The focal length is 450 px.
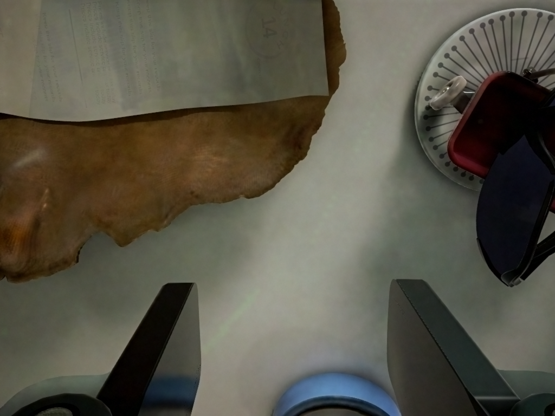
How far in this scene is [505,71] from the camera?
21.4 cm

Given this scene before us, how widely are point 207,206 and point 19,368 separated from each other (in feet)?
0.683

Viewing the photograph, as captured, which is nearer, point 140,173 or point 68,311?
point 140,173

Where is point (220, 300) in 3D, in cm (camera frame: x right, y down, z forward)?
(-4.0, 6.5, 32.0)

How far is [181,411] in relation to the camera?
75 mm

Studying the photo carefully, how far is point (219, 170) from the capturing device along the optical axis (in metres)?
0.253

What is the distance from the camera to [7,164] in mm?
266

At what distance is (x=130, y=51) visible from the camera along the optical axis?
0.858ft

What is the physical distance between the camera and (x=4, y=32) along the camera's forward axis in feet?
0.860

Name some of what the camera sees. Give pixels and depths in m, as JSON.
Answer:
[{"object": "blue tape ring", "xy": [347, 397], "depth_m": 0.302}]

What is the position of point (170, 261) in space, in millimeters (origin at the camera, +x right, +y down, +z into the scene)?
(-74, 37, 316)

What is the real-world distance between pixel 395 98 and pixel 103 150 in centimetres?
18.1

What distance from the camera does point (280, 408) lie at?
32.1 cm

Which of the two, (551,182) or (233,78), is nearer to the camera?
(551,182)

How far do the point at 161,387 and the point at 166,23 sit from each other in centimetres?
23.3

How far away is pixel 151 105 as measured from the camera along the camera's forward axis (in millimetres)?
270

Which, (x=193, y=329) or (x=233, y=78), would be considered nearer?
(x=193, y=329)

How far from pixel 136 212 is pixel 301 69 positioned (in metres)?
0.123
